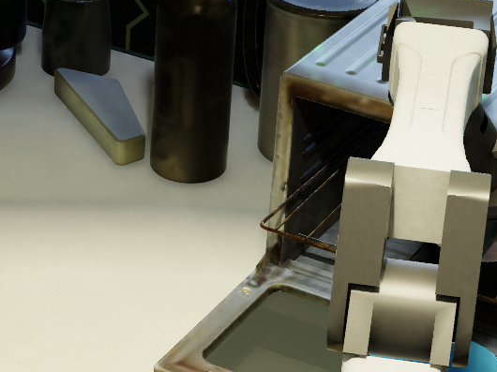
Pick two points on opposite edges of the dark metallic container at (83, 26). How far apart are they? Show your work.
Physical size ≈ 7.3 cm
Edge pixels: (42, 26), (110, 26)
Size in pixels = 110 - 42 = 68 px
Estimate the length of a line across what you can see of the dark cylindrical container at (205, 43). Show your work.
Physical size ≈ 7.7 cm
Edge pixels: (153, 77), (232, 81)
Size in pixels = √((232 - 153)² + (81 - 77)²) = 79 px
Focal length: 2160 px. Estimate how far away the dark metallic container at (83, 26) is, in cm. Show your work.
Depth = focal length · physical size / size in pixels = 2160 · 7.3 / 68 = 231.9 cm
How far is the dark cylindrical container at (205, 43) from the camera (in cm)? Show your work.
Depth = focal length · physical size / size in pixels = 2160 · 7.7 / 79 = 210.5 cm
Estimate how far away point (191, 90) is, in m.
2.100
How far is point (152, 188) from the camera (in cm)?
213.6
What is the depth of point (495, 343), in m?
1.792
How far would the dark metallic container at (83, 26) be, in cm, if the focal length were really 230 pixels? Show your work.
Depth = focal length · physical size / size in pixels = 230 · 7.3 / 68 = 24.7 cm
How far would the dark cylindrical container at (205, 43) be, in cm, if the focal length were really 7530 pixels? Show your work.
Depth = focal length · physical size / size in pixels = 7530 · 7.7 / 79 = 733.9 cm
